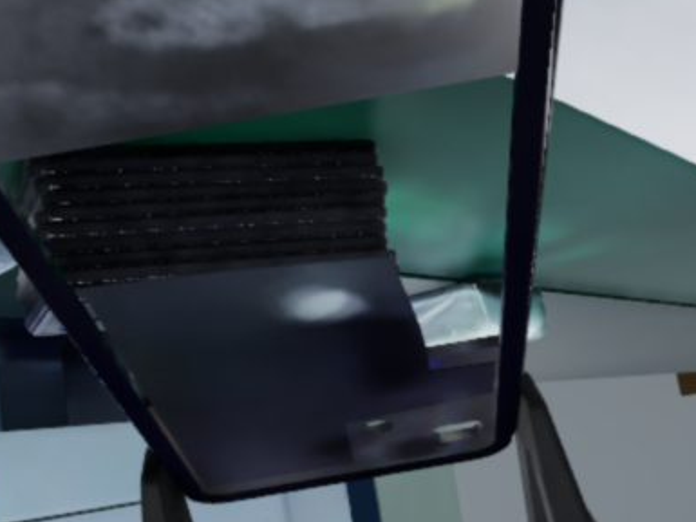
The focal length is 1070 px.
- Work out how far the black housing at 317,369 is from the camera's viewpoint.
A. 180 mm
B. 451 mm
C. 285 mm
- A
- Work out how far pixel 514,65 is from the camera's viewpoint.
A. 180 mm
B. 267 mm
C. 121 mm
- C
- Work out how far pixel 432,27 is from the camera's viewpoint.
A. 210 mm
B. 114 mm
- B
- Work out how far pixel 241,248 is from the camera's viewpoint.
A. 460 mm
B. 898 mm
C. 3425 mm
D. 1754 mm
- A
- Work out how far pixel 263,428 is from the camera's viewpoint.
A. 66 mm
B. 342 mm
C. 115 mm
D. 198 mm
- D
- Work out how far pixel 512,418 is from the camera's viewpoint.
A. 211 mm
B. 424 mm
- A
